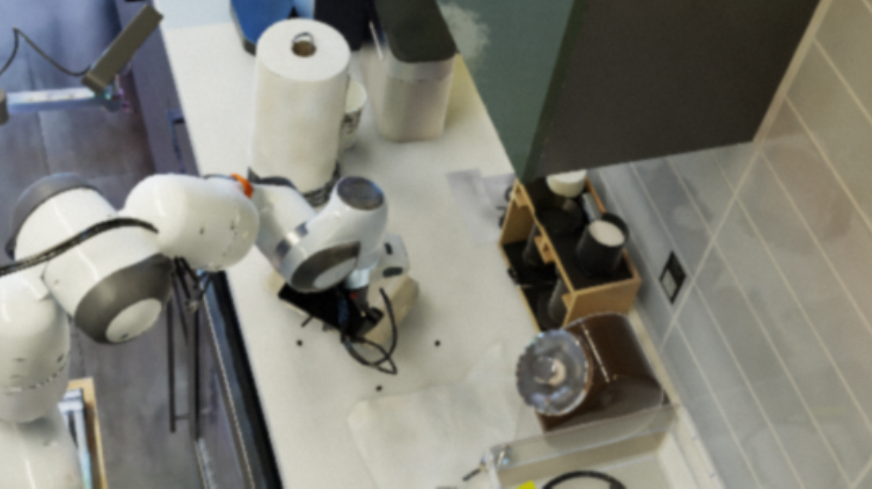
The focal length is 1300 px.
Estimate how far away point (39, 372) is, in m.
1.476
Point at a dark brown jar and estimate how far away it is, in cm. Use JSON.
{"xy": [620, 396], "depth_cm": 195.1}
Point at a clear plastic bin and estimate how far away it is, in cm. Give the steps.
Location: (628, 458)
Endpoints: (495, 445), (705, 445)
Span in pixels = 705 - 495 = 210 px
True span ≈ 32.7 cm
Distance from the camera = focal length × true span / span in pixels = 1300 × 32.7 / 210 = 202.4 cm
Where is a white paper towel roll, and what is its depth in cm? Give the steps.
Location: (305, 157)
Endpoints: (252, 103), (345, 107)
Span in pixels = √((345 - 252)² + (107 - 103)²) = 93 px
True span ≈ 15.1 cm
Distance from the camera = focal length × true span / span in pixels = 1300 × 15.1 / 93 = 211.1 cm
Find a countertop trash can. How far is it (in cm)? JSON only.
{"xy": [395, 18], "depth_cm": 233.6}
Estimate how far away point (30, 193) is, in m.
1.472
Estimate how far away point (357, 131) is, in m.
2.428
